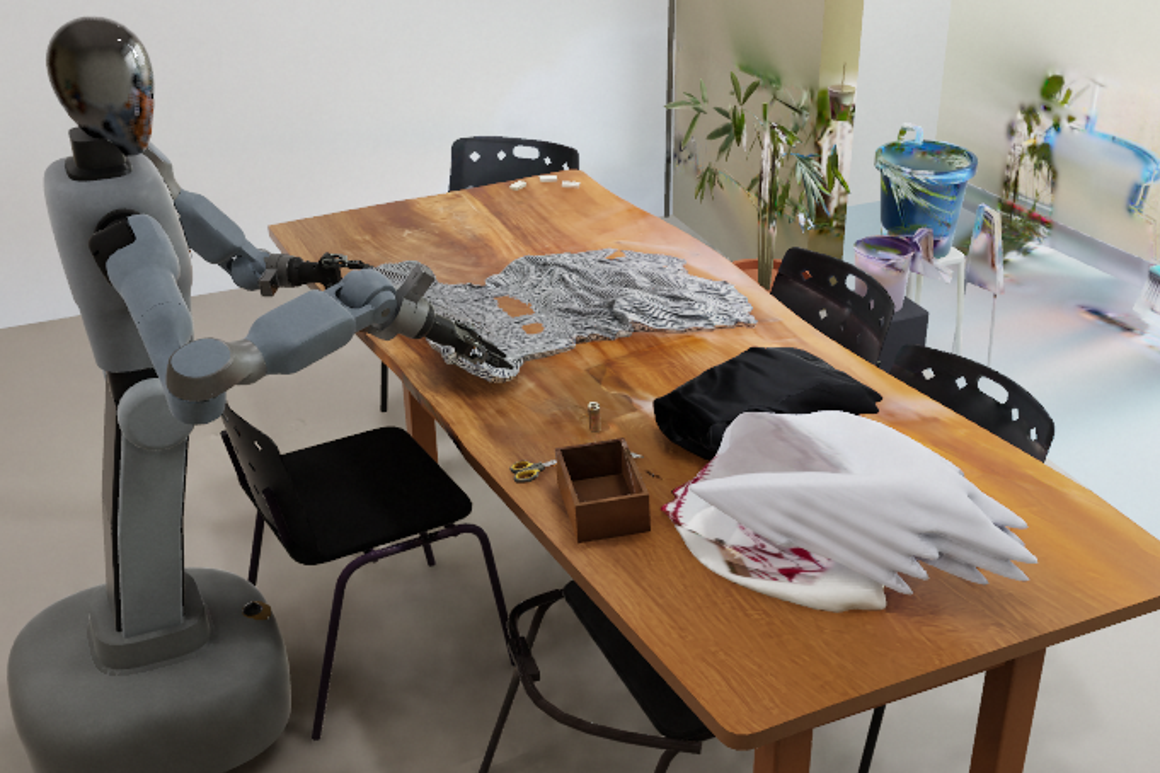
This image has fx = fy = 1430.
Check which of the wooden box and the chair at column 310, row 491 is farther from the camera.
Answer:
The chair
Okay, and how long is the white cloth in feet?
Answer:
Approx. 1.9 feet
How far is the black seat at column 673, row 727 from the wooden box at column 608, row 470 in feet?
Answer:
Approx. 1.6 feet
